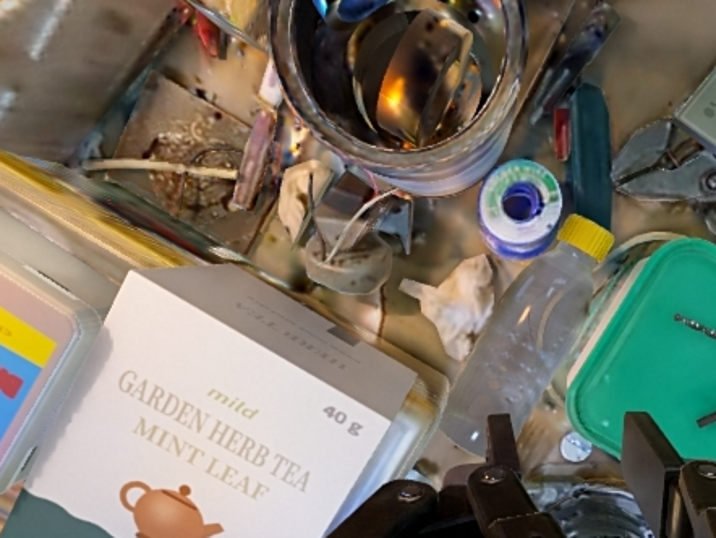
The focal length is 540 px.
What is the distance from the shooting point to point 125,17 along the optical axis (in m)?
0.353

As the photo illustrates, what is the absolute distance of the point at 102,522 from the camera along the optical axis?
220 mm

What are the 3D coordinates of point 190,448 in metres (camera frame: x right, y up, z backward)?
(-0.056, -0.069, -0.210)

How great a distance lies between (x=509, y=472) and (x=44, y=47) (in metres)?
0.324

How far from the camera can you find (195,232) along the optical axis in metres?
0.384

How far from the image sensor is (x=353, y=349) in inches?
9.90

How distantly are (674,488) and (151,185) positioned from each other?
361mm

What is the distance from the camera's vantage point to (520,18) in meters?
0.210

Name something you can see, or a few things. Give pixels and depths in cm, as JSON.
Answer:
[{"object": "white parts box", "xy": [93, 31], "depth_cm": 34.6}, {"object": "dark teal bar", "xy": [590, 125], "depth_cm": 32.0}, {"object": "blue solder spool", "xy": [514, 177], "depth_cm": 31.1}]

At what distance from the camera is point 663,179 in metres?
0.305

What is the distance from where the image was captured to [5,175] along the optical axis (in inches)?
10.61

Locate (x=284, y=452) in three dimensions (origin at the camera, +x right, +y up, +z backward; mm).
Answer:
(-23, -71, -202)

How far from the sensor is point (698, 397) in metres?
0.258
